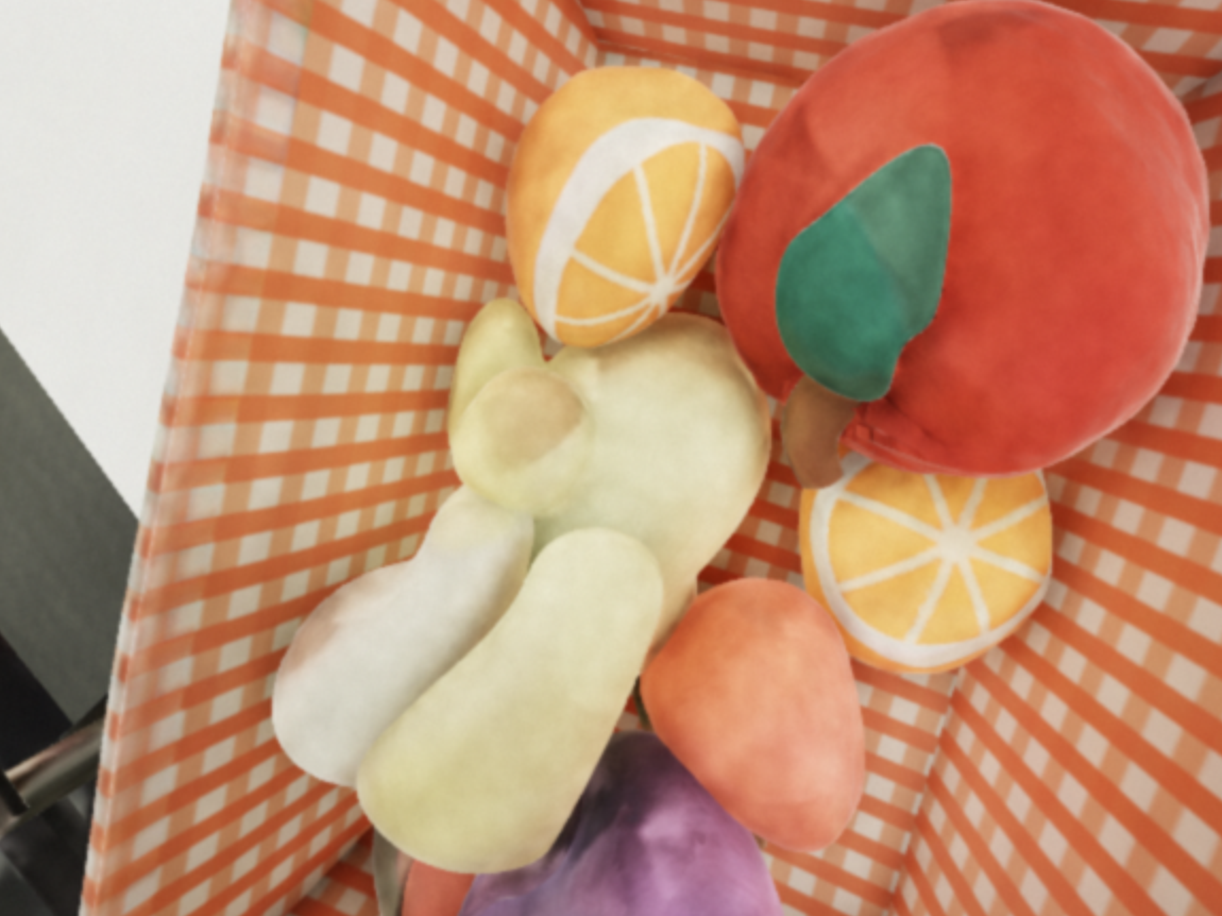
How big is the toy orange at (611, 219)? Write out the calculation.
Physical size ≈ 5.9 cm
Endpoints: (574, 346), (656, 68)
Size in the image = sqrt((656 - 574)^2 + (346 - 68)^2) = 290 px
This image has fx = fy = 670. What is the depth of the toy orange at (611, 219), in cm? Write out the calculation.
Depth = focal length * physical size / size in the image = 670 * 5.9 / 290 = 13.6 cm
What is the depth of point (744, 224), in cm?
12.2
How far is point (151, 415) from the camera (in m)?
0.228
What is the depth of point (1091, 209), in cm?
8.7
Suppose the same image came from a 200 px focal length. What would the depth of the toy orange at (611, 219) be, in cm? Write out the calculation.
Depth = focal length * physical size / size in the image = 200 * 5.9 / 290 = 4.1 cm
